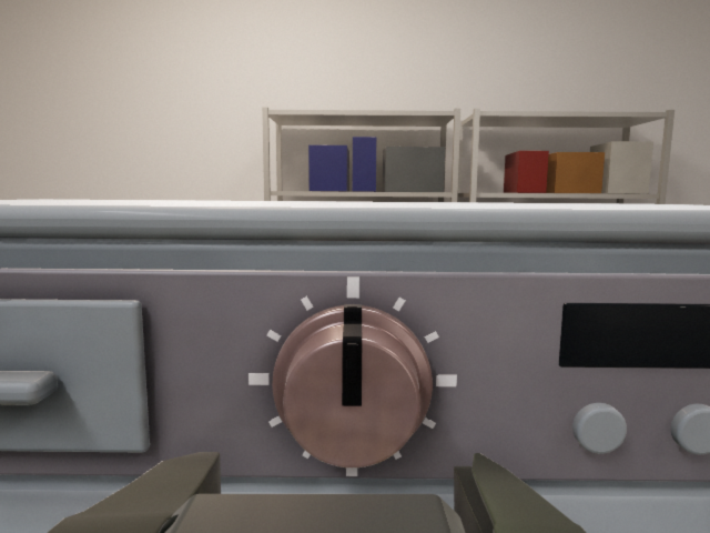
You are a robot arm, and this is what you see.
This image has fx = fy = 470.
- Tell me the distance from the camera to the washing machine dial @ (361,405).
- Approx. 13.2 centimeters
- What is the distance between the spot at (504,485) and the washing machine dial @ (361,405), measured point to point?
- Approx. 4.7 centimeters
- Give me the range from the camera to the spot at (216,446).
- Approx. 15.4 centimeters
- What is the depth value of the spot at (504,485)?
- Approx. 9.4 centimeters
- Work out how far the spot at (310,381) is from the camera's viewpoint.
- Approx. 13.1 centimeters
